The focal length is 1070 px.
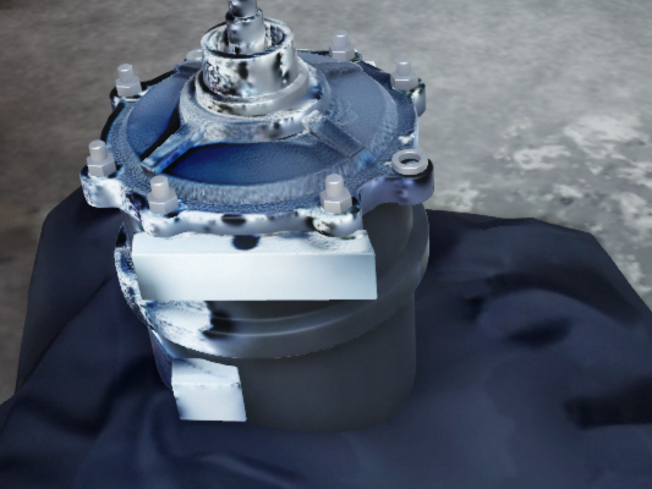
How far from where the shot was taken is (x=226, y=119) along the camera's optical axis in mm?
433

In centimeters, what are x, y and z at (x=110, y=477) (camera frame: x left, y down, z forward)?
(9.1, 9.8, 45.0)

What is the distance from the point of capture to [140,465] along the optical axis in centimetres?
45.4

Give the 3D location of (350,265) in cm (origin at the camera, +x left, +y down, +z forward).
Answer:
(-0.9, 0.8, 40.2)

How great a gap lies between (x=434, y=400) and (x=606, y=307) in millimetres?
125

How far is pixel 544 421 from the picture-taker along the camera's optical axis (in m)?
0.506

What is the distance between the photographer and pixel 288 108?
0.437m

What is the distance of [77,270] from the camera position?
0.597 metres

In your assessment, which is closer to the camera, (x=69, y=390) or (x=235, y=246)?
(x=235, y=246)

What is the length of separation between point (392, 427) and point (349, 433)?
2.5 cm

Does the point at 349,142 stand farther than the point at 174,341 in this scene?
No

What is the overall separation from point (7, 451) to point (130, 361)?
0.082 metres

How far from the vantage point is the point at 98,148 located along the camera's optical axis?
1.424 ft

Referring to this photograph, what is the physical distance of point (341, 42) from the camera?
0.500 meters

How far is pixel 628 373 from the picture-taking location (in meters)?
0.531

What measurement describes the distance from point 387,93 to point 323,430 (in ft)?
0.513

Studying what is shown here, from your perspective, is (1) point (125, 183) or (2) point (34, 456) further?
(2) point (34, 456)

